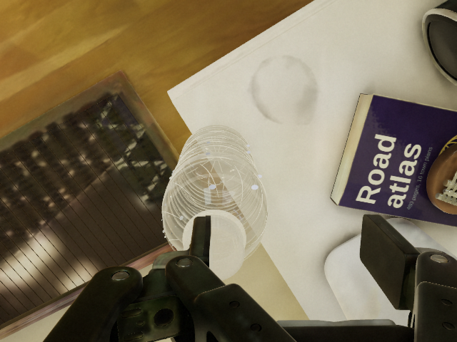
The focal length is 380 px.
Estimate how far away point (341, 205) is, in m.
0.352
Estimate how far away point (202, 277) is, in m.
0.107
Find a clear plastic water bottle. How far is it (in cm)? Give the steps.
Location: (216, 184)
Edge pixels: (168, 183), (266, 197)
Size in the image = sqrt((266 - 168)**2 + (197 - 183)**2) = 99 px
Physical size ~ 5.6 cm
Distance = focal length * physical size / size in the image = 380 * 5.6 / 99 = 21.5 cm
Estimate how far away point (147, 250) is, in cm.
112.7
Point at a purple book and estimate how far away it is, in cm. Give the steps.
Location: (395, 145)
Edge pixels: (392, 215), (413, 101)
Size in the image = sqrt((413 - 392)**2 + (215 - 101)**2) = 116 px
Physical size ~ 10.6 cm
Distance = focal length * physical size / size in the image = 380 * 10.6 / 116 = 34.7 cm
